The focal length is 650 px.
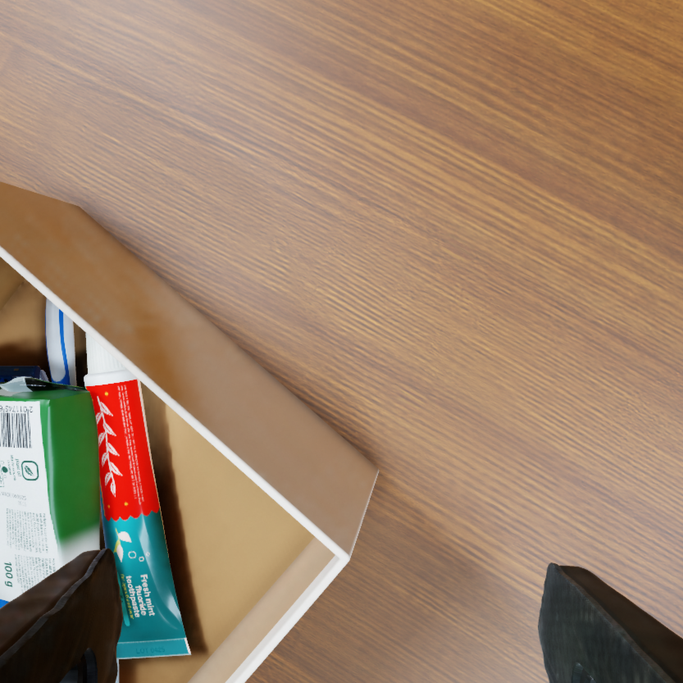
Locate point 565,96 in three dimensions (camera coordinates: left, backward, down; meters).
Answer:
(-0.092, -0.265, -0.101)

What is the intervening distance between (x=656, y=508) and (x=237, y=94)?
0.250m

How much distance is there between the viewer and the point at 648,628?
0.072 meters

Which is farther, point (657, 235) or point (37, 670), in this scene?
point (657, 235)

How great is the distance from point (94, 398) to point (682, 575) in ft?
0.833

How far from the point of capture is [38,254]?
0.690 ft

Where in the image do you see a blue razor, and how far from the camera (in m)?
(2,375), 0.293 m

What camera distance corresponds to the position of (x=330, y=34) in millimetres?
279

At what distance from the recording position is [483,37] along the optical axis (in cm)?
27.0

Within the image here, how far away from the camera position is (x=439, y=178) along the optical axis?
0.274 m

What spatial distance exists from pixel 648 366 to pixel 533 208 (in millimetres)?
80

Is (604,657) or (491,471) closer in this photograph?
(604,657)

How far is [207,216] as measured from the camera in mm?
290

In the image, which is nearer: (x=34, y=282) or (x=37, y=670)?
(x=37, y=670)

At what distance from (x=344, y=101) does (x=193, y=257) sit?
0.310ft

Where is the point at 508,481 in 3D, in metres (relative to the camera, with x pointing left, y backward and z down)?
(-0.071, -0.274, 0.059)

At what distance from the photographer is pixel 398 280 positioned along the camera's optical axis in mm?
278

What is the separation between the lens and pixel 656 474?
265 mm
